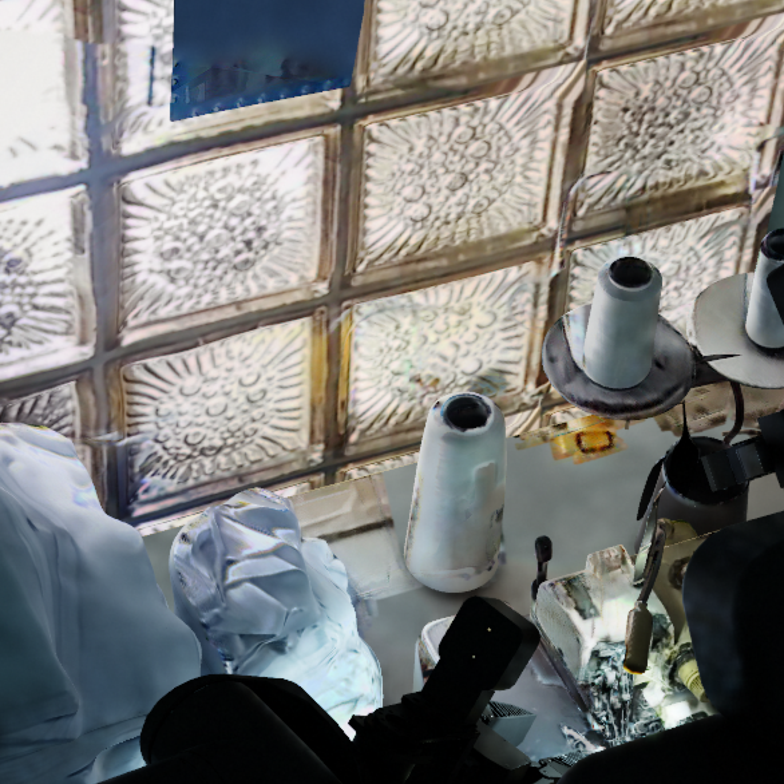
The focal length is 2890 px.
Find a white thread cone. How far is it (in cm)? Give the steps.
Location: (632, 319)
Edges: (588, 319), (656, 328)
Apparent span = √((656 - 588)² + (328 - 319)²) = 69 px
Physical span ≈ 5.2 cm
Depth = focal length × physical span / apparent span = 2890 × 5.2 / 69 = 217.8 cm
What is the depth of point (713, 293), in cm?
232.0
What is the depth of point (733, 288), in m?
2.326
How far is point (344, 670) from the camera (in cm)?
210.5
